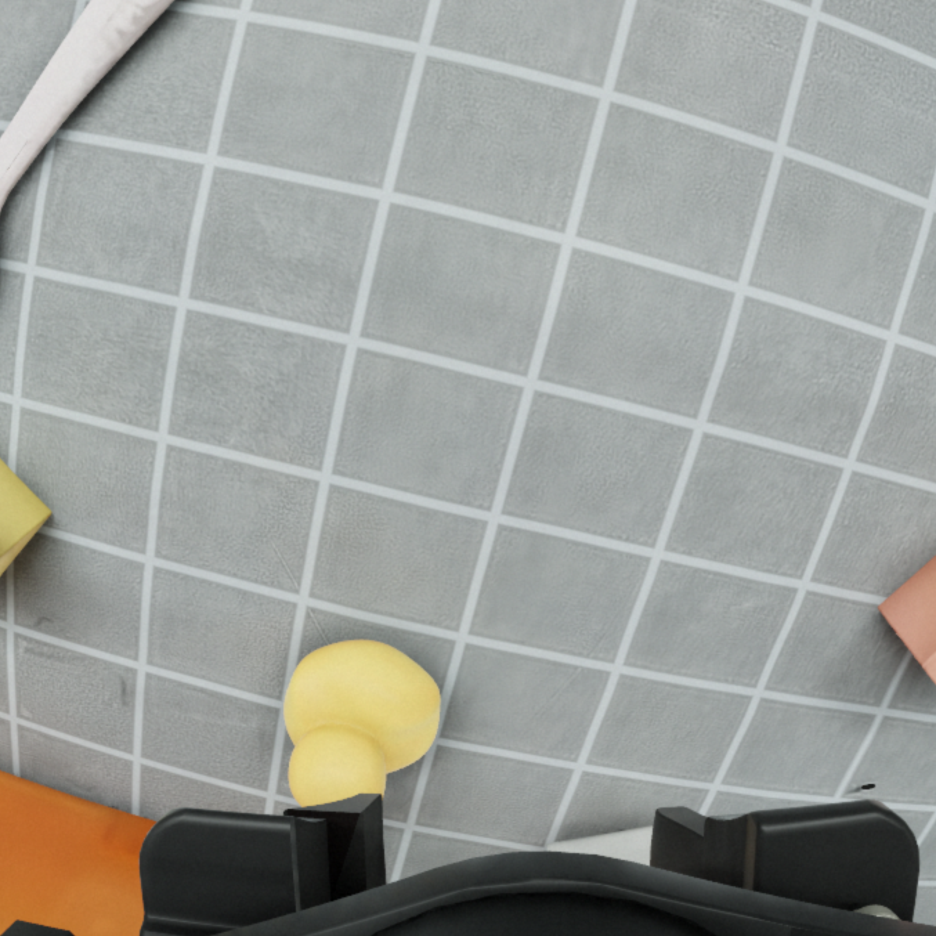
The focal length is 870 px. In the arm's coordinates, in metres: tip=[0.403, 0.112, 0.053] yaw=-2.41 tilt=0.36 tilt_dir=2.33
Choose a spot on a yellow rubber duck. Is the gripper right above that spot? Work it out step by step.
Yellow rubber duck: pixel (350, 716)
Spot straight below the gripper: (508, 629)
Gap right in the picture ≈ -0.045 m
Gap up in the picture ≈ -0.015 m
Picture right, in the arm's axes = (cos(yaw), sin(yaw)) = (cos(-2.41), sin(-2.41)) = (-0.744, -0.668)
Picture up, in the arm's axes = (-sin(yaw), cos(yaw)) = (0.668, -0.744)
Move = gap right × picture right + gap up × picture up = -0.045 × (-0.744, -0.668) + (-0.015) × (0.668, -0.744) = (0.023, 0.041) m
Target = tip + move = (0.403, 0.112) + (0.023, 0.041) = (0.426, 0.153) m
Length of the move = √(0.023² + 0.041²) = 0.047 m
Lined up (within 0.02 m)? 0.047 ≥ 0.02, so no
